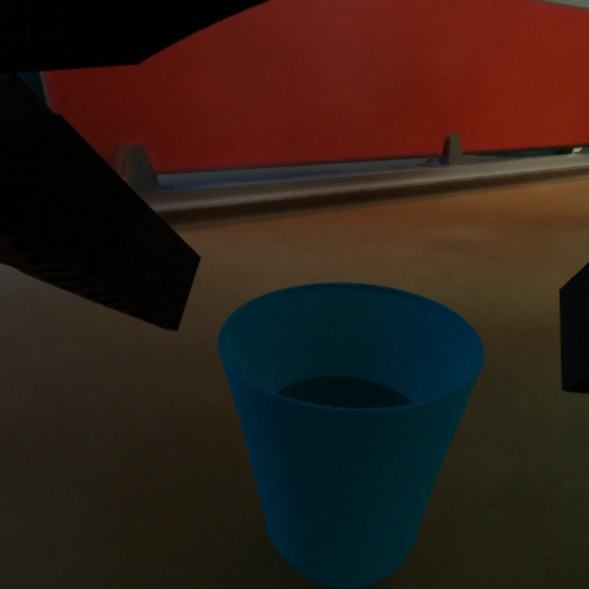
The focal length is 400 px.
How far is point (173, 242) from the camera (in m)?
0.122
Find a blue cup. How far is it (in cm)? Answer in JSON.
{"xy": [319, 365], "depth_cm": 16.6}
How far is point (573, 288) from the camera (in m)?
0.097
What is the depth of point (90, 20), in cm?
1.7
